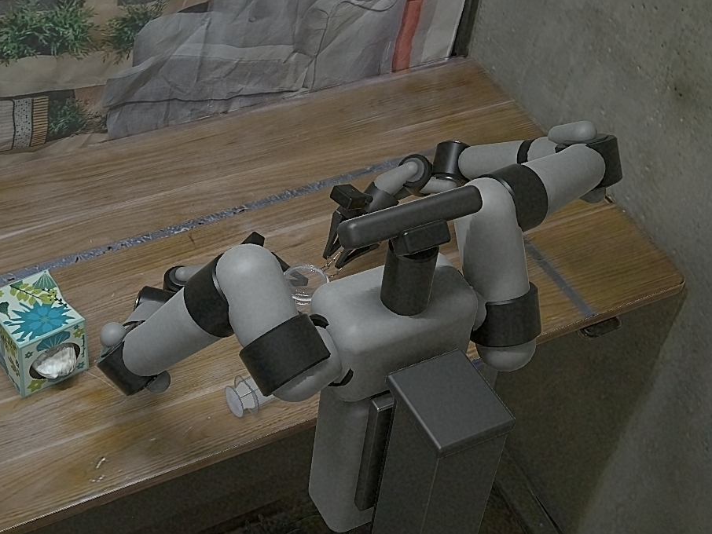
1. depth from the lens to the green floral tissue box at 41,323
1.82 m.
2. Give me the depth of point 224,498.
2.80 m.
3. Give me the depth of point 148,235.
2.14 m.
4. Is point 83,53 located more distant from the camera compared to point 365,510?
Yes.
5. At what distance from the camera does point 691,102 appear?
2.07 m.
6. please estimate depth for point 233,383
1.92 m.
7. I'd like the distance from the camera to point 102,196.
2.20 m.
